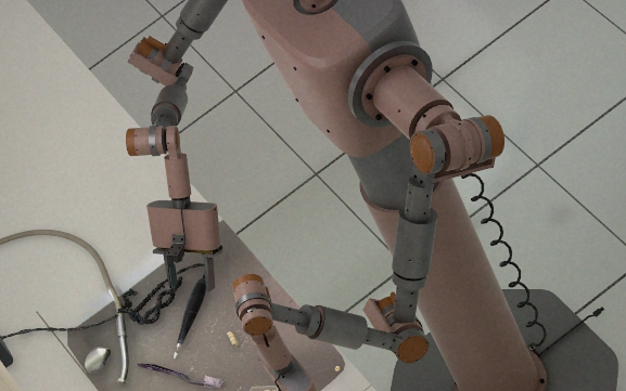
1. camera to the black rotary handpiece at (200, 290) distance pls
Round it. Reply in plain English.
About 4.0 m.
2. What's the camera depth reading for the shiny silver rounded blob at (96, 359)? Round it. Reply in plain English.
About 4.0 m.
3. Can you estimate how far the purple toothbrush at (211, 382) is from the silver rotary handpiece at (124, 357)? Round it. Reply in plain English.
About 0.2 m, straight-line.
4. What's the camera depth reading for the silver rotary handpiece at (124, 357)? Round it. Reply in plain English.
The camera is 4.0 m from the silver rotary handpiece at (124, 357).
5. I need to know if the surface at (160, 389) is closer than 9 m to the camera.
Yes.
